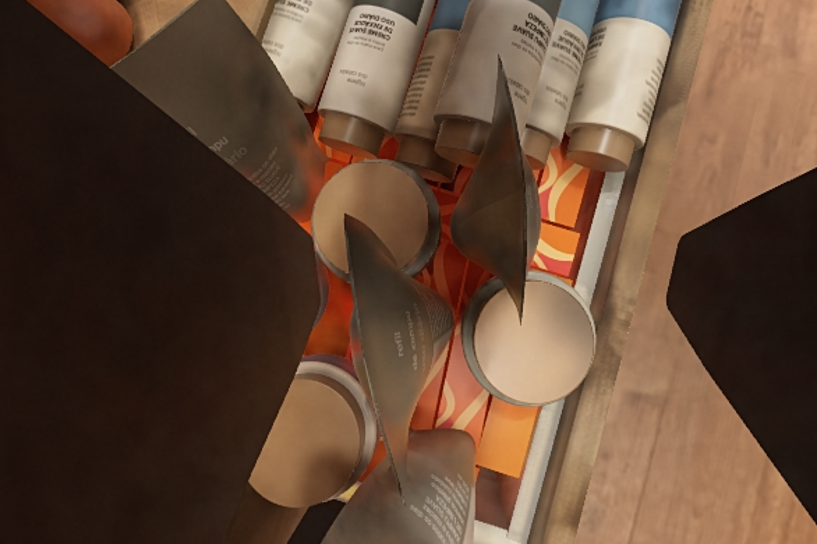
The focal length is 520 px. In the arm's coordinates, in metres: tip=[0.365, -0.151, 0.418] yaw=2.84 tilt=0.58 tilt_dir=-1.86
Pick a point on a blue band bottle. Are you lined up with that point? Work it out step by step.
Blue band bottle: at (632, 43)
Going straight down, the gripper lands at: (458, 273)
Error right in the picture ≈ 0.121 m
Error up in the picture ≈ 0.158 m
Picture right, in the arm's axes = (cos(yaw), sin(yaw)) = (cos(2.84), sin(2.84)) = (-0.955, 0.297)
Picture up, in the arm's axes = (-sin(yaw), cos(yaw)) = (-0.297, -0.955)
Move = error right * picture right + error up * picture up = 0.121 * (-0.955, 0.297) + 0.158 * (-0.297, -0.955) = (-0.162, -0.115) m
New position = tip + move = (0.365, -0.151) + (-0.162, -0.115) = (0.203, -0.266) m
Distance to move = sqrt((-0.162)^2 + (-0.115)^2) = 0.199 m
Lined up (within 0.02 m)? 0.199 >= 0.02, so no
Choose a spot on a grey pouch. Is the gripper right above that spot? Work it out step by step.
Grey pouch: at (501, 197)
Going straight down, the gripper lands at: (458, 273)
Error right in the picture ≈ 0.017 m
Error up in the picture ≈ 0.034 m
Picture right, in the arm's axes = (cos(yaw), sin(yaw)) = (cos(2.84), sin(2.84)) = (-0.955, 0.297)
Picture up, in the arm's axes = (-sin(yaw), cos(yaw)) = (-0.297, -0.955)
Move = error right * picture right + error up * picture up = 0.017 * (-0.955, 0.297) + 0.034 * (-0.297, -0.955) = (-0.026, -0.027) m
New position = tip + move = (0.365, -0.151) + (-0.026, -0.027) = (0.339, -0.178) m
Distance to move = sqrt((-0.026)^2 + (-0.027)^2) = 0.037 m
Lined up (within 0.02 m)? 0.037 >= 0.02, so no
